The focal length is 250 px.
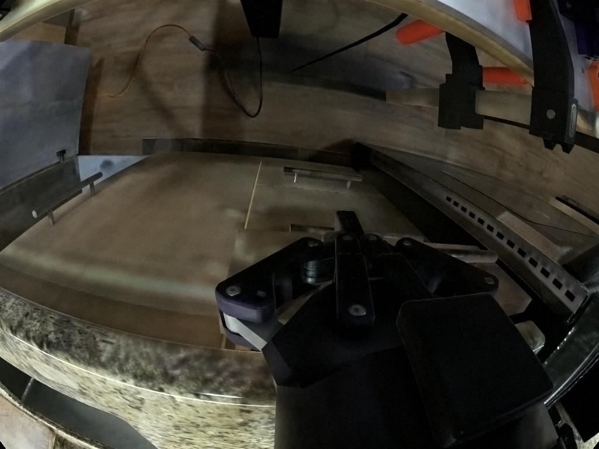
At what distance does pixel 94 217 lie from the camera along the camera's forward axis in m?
0.303

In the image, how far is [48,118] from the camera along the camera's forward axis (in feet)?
1.525

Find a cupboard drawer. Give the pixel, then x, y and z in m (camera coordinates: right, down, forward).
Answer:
[348, 183], at (0.116, -0.096, 0.592)

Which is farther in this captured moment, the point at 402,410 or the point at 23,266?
the point at 23,266

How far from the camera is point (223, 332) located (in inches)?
5.81

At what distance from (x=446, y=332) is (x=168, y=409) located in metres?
0.168

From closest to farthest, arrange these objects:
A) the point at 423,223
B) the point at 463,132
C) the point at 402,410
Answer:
the point at 402,410, the point at 423,223, the point at 463,132

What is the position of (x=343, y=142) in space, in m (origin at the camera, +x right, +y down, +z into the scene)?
(0.161, -0.304, 0.900)

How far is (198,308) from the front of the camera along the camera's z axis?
0.658ft

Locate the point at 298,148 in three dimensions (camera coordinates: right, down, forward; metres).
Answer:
(-0.005, -0.265, 0.859)

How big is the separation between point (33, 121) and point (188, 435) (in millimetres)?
872

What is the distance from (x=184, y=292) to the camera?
0.216 m

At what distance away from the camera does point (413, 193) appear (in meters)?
0.476

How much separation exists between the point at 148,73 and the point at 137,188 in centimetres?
60.7

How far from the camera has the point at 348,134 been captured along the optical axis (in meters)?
0.888

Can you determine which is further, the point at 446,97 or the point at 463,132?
the point at 463,132

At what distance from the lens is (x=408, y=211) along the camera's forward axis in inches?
19.47

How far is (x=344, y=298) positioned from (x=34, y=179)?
0.952m
